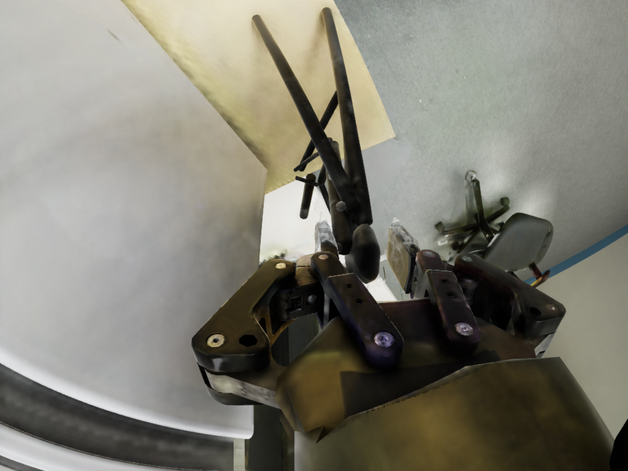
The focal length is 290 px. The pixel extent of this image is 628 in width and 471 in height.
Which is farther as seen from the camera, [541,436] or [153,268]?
[153,268]

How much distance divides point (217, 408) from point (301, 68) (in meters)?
0.315

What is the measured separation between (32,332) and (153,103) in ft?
0.571

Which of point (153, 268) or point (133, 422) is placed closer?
point (133, 422)

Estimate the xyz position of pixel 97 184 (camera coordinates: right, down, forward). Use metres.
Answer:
(-0.110, -0.026, 0.119)

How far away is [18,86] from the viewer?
0.077 m

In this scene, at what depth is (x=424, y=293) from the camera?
0.108m

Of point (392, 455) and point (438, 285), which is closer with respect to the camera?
point (392, 455)

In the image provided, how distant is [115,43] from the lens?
0.151 metres

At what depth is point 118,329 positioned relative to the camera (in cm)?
10.4

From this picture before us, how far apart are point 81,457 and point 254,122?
13.55 inches

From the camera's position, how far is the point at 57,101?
0.101 m

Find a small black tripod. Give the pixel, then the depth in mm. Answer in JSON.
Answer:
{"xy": [343, 206], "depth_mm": 140}

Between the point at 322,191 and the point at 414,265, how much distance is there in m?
0.156

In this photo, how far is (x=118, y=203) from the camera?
5.07 inches

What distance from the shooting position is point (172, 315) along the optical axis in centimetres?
13.7

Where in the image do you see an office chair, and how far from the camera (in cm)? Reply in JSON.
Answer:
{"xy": [520, 235], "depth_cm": 121.2}

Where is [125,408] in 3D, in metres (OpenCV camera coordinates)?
(-0.079, 0.073, 0.090)

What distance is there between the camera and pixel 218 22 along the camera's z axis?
23.3 centimetres
